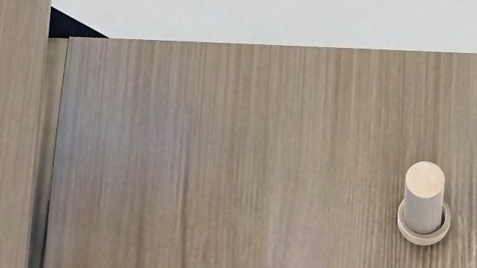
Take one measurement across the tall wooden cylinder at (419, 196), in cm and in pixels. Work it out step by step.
Real size ≈ 2.9 cm
Opposite edges: (404, 196), (442, 198)
Size in the image = √((442 - 404)² + (198 - 196)²) = 38 px
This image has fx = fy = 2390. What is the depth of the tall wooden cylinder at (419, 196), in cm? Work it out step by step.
Distance from the camera = focal length × real size / size in the image = 2390 × 2.9 / 38 = 182.4 cm
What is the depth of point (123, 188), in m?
1.876
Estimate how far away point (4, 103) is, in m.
1.760
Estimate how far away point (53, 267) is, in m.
1.848
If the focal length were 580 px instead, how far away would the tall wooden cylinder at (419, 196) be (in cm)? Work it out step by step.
Distance from the camera = focal length × real size / size in the image = 580 × 2.9 / 38 = 44.3 cm
